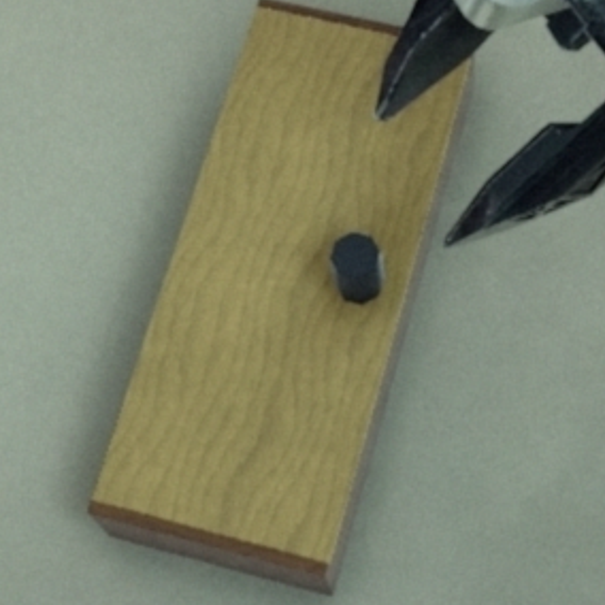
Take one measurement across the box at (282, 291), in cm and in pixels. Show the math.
True size ≈ 17.9 cm
Opposite edges: (207, 564), (359, 17)
Apparent size = √((359 − 207)² + (564 − 17)²) = 568 px
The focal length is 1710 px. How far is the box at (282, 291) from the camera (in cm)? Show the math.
Depth = focal length × true size / apparent size = 1710 × 17.9 / 568 = 53.9 cm
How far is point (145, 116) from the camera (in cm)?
58.1
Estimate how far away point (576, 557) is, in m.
0.514
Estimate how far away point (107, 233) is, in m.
0.565
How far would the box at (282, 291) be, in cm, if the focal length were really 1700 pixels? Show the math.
Depth = focal length × true size / apparent size = 1700 × 17.9 / 568 = 53.6 cm
